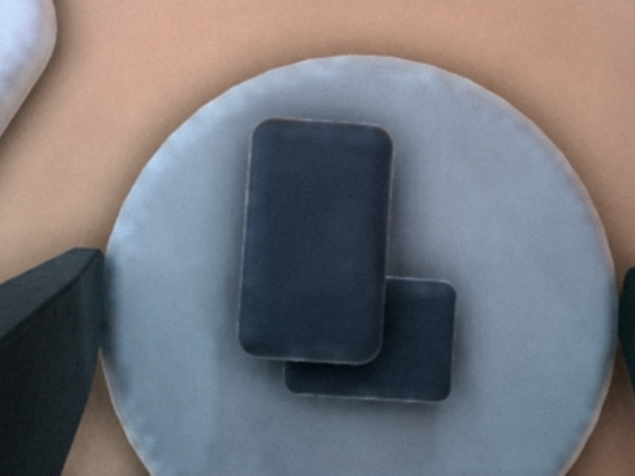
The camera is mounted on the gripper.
which one closer to camera, the point at 622,0 or the dark navy rectangular block at 319,286?

The dark navy rectangular block at 319,286 is nearer the lens.

depth of the point at 277,160
Use inches.

Its depth is about 4 inches.

What is the depth value of the point at 228,135, in inches?

Close to 4 inches.

How far is the point at 315,258 from me, looking through this camera, in inches?

I'd estimate 4 inches.

What depth would a depth sensor at the camera report for the point at 204,164, in inches?

Somewhere near 4 inches.

For the log: distance between the point at 204,164 and the point at 468,414, in inches?

The distance is about 2 inches.

What depth does the camera see the point at 468,414 at, in inches?

Estimated at 4 inches.

Report the depth value at the point at 492,303. Use inches.

Its depth is about 4 inches.

